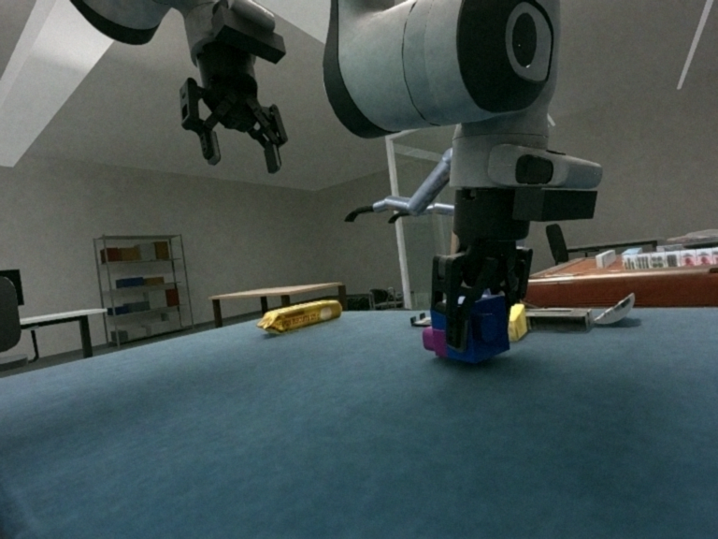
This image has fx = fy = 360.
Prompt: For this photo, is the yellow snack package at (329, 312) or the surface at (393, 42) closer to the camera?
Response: the surface at (393, 42)

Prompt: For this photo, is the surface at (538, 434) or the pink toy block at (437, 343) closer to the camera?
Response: the surface at (538, 434)

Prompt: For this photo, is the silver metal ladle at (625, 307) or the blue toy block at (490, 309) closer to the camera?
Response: the blue toy block

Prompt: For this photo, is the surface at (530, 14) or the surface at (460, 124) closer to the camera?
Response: the surface at (530, 14)

